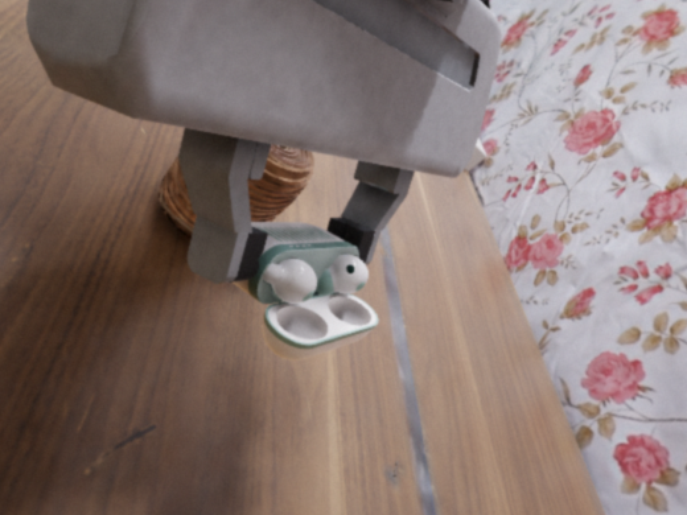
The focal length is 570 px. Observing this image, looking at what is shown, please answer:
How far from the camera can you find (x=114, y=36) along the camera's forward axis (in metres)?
0.112

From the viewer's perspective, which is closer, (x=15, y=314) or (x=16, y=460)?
(x=16, y=460)

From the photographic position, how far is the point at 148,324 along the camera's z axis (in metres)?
0.293

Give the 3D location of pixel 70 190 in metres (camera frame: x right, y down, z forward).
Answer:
(-0.146, -0.036, 0.311)

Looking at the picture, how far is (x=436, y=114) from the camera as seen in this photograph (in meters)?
0.229

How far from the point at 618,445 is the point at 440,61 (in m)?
0.501

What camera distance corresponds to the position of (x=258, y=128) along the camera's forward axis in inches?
5.89

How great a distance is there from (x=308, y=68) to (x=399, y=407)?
29.8 centimetres

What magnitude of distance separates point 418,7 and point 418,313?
35.7 cm

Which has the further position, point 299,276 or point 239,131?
point 299,276

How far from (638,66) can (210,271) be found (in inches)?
33.01

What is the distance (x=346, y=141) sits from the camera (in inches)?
7.25

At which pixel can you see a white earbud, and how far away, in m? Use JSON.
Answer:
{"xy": [299, 289], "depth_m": 0.189}

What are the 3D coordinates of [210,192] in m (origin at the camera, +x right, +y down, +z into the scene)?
(-0.038, -0.019, 0.167)

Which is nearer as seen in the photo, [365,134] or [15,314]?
[365,134]

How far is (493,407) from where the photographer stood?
20.01 inches

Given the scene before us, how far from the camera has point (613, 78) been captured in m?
0.835

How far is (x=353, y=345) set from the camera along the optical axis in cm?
41.1
